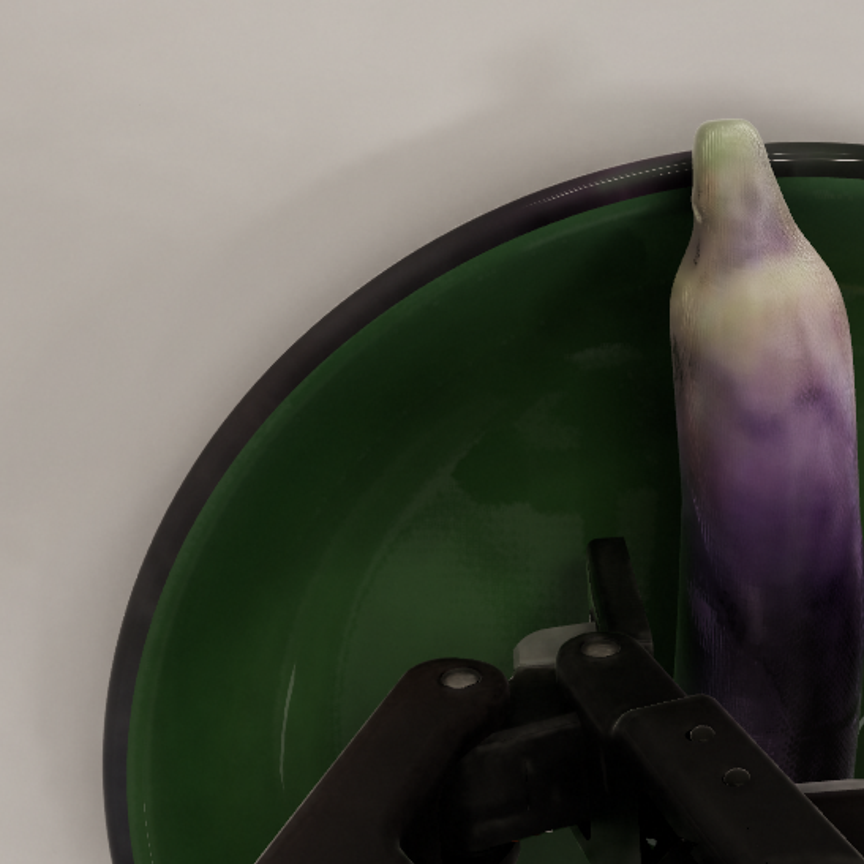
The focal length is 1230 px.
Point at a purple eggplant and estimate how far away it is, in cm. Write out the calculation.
Position in the image: (768, 420)
Endpoints: (679, 451), (857, 450)
Size in the image = √((857 − 679)² + (451 − 450)²) = 178 px
True size ≈ 2.7 cm
Depth = focal length × true size ÷ size in the image = 1230 × 2.7 ÷ 178 = 18.7 cm
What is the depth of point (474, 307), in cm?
19.4
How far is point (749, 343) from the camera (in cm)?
16.8
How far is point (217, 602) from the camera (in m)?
0.206
